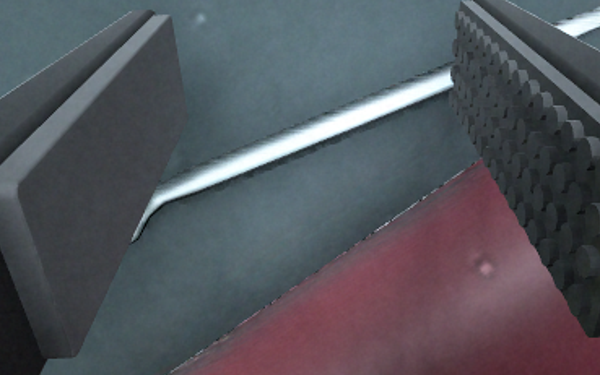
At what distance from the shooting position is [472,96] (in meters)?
0.091

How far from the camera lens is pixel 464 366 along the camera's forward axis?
0.326ft

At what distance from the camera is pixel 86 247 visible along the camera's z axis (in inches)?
2.42

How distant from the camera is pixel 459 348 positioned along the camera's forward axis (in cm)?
10.0

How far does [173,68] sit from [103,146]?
0.038 meters

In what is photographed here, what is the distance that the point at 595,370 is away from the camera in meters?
0.098

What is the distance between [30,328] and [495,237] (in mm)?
80

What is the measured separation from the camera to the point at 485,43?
0.273 feet

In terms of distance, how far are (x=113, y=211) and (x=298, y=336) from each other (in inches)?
1.92

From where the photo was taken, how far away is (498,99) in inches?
3.10

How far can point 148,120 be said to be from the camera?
0.086 m

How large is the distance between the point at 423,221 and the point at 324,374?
3.4 cm

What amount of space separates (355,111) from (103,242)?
6.9 centimetres

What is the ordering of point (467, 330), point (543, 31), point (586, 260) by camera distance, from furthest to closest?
point (467, 330) → point (543, 31) → point (586, 260)

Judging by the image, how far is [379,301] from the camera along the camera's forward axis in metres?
0.105

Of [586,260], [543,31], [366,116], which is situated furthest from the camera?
[366,116]

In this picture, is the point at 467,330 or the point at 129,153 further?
the point at 467,330

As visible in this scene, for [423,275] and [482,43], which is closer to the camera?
[482,43]

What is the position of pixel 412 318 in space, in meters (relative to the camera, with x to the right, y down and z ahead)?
(0.020, 0.024, 0.103)

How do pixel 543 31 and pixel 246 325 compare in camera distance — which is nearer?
pixel 543 31

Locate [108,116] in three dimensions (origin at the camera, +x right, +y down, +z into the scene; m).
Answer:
(-0.023, -0.009, 0.069)

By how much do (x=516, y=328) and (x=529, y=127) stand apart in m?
0.047

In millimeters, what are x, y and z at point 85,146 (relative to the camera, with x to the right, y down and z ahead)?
(-23, -4, 62)
